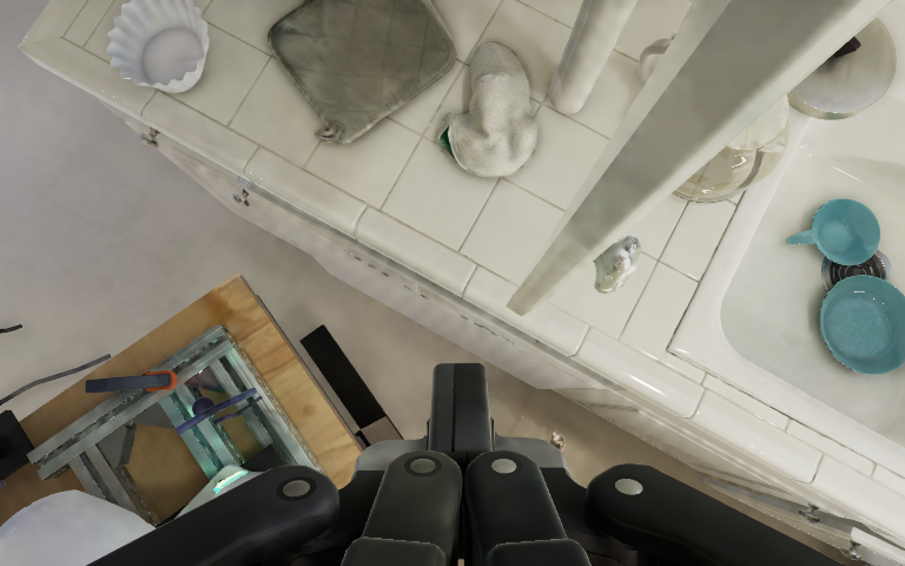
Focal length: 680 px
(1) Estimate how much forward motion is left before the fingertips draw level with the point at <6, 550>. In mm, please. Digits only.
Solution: 227
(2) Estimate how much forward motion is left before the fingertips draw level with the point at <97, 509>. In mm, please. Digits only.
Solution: 267
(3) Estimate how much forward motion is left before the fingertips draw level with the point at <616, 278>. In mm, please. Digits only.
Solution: 155
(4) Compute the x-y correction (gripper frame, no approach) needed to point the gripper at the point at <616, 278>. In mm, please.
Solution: right: 72, down: 23
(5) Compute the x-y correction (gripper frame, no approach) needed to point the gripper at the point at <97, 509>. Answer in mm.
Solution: left: 250, down: 230
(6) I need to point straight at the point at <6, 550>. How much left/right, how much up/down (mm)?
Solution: left: 289, down: 230
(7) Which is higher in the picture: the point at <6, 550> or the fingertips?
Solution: the fingertips
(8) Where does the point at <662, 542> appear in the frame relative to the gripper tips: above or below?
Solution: below
